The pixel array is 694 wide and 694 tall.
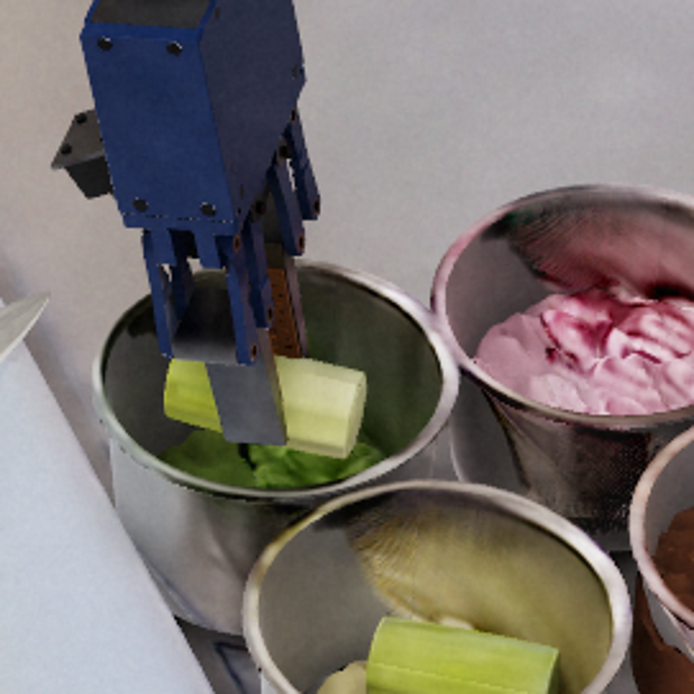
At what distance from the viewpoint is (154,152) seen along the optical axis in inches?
72.13

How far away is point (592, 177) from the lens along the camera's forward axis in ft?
7.342

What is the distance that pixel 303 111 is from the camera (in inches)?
89.05

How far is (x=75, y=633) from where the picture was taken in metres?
2.002

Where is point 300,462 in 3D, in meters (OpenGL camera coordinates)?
(-0.017, -0.042, -2.084)

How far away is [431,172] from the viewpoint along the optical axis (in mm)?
2237

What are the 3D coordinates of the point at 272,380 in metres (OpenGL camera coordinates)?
(-0.025, -0.011, -1.922)

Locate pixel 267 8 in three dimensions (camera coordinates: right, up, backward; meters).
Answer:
(-0.026, 0.109, -1.858)

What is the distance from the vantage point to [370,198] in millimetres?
2225

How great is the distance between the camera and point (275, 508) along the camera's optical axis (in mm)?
1988

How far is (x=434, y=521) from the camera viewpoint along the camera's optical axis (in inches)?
78.33

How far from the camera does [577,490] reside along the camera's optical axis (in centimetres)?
204.1

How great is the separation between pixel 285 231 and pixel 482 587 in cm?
16.6
